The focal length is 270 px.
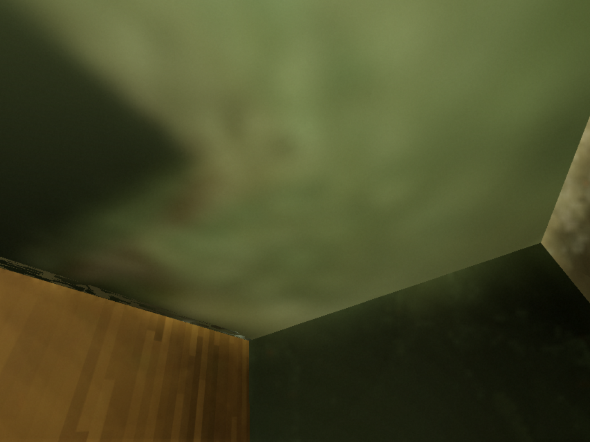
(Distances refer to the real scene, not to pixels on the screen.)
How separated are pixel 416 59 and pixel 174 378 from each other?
2083mm

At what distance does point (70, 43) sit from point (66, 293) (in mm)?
1272

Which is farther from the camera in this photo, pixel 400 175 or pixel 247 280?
pixel 247 280

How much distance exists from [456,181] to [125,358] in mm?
1936

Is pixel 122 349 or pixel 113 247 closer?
pixel 113 247

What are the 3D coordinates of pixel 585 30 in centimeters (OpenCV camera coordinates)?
(85.3, -56.1, 73.2)

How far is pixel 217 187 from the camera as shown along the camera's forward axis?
1071 mm

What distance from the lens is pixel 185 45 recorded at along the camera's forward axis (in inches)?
27.61

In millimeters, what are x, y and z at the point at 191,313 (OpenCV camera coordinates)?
(-687, 622, 1921)

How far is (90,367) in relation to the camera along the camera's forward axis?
1.439 metres

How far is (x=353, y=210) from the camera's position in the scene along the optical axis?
1264 mm

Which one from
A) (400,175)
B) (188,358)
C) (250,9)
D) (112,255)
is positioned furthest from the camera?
(188,358)

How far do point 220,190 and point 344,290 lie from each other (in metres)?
1.238

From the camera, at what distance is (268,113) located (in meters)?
0.857

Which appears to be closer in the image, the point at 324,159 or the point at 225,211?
the point at 324,159

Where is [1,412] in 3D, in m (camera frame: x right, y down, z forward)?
(-1.099, 0.725, 1.142)

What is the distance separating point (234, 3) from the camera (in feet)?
2.107

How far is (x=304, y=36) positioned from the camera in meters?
0.703

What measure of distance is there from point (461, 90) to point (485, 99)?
11.6cm

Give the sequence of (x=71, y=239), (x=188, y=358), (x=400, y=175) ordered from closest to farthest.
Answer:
(x=400, y=175), (x=71, y=239), (x=188, y=358)

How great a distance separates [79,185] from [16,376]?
2.852 ft

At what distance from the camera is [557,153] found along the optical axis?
110.6cm

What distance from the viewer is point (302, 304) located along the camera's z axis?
6.705ft
